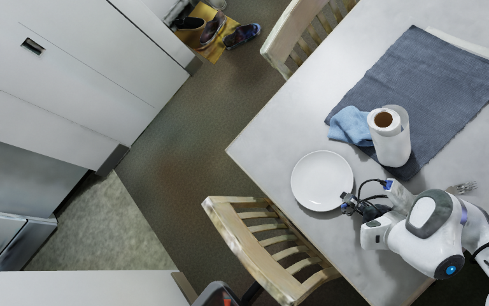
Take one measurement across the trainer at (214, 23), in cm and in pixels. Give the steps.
Real size ≈ 28.5 cm
Edge pixels: (200, 43), (222, 13)
Apparent size = sqrt((222 - 200)^2 + (43 - 13)^2) = 37 px
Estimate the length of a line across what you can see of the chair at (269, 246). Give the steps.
Real size ≈ 40.9 cm
Edge pixels: (221, 196), (312, 291)
Apparent size = sqrt((312 - 221)^2 + (291 - 196)^2) = 132 px
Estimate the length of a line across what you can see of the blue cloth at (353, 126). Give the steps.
Real size ≈ 11.2 cm
Edge pixels: (349, 142), (358, 109)
Apparent size = sqrt((358 - 349)^2 + (142 - 109)^2) = 34 px
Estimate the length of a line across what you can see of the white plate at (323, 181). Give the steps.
Real size ≈ 19.5 cm
Edge pixels: (291, 181), (353, 181)
Apparent size = 353 - 291 = 62 px
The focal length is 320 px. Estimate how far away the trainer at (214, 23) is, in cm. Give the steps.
Distance from the camera = focal length * real size / apparent size = 320 * 28.5 / 37 = 246.5 cm
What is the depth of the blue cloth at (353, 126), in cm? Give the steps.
Distance from the camera = focal length * real size / apparent size = 320 * 11.2 / 34 = 105.4 cm
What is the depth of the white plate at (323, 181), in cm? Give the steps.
Distance from the camera = focal length * real size / apparent size = 320 * 19.5 / 62 = 100.6 cm
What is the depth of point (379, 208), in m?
0.82
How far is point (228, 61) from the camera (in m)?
2.39
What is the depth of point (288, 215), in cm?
104.6
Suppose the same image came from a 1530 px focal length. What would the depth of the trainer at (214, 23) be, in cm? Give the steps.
Distance from the camera = focal length * real size / apparent size = 1530 * 28.5 / 37 = 1178.5 cm
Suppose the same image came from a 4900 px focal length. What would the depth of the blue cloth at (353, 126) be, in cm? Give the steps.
Distance from the camera = focal length * real size / apparent size = 4900 * 11.2 / 34 = 1614.1 cm
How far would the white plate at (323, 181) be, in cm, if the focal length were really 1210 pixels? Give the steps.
Distance from the camera = focal length * real size / apparent size = 1210 * 19.5 / 62 = 380.6 cm
